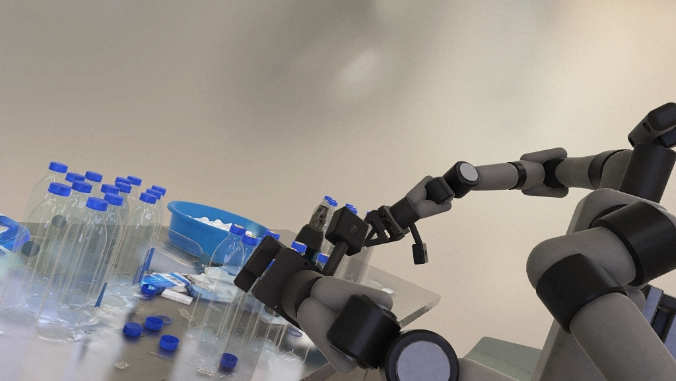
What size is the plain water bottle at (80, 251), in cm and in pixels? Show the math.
True span ≈ 20.4 cm
Opposite edges: (52, 337), (99, 198)
Apparent span = √((99 - 52)² + (337 - 198)²) = 147 px
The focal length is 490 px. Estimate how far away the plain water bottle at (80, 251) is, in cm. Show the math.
Depth = focal length · true span / apparent span = 490 · 20.4 / 147 = 68.0 cm
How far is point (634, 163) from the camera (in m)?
0.78
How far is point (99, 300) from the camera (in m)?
0.78
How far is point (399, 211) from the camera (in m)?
1.02
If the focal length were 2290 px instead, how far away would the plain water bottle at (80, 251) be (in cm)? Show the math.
Depth = focal length · true span / apparent span = 2290 · 20.4 / 147 = 317.8 cm
